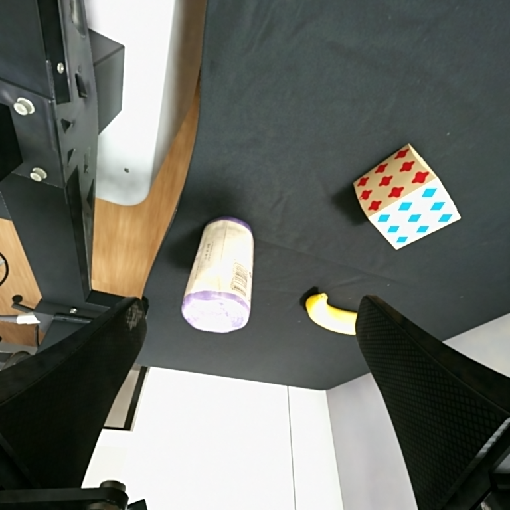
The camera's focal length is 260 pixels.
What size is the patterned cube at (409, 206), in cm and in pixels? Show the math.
Actual size ≈ 7.7 cm
Edge pixels: (379, 164), (428, 233)
Size in the image = sqrt((428 - 379)^2 + (233 - 164)^2) = 85 px
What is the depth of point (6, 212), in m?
0.276
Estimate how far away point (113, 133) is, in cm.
34.3
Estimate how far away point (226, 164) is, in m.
0.250
